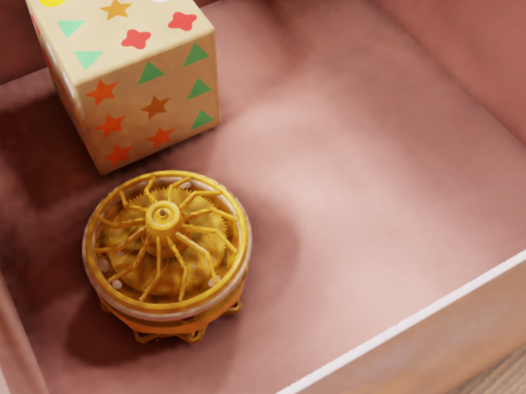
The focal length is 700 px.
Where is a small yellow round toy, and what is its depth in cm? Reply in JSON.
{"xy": [154, 268], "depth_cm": 20.4}
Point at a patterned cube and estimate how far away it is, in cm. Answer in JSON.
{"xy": [130, 15], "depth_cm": 23.3}
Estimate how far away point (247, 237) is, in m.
0.210
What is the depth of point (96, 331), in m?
0.218
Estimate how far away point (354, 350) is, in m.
0.121
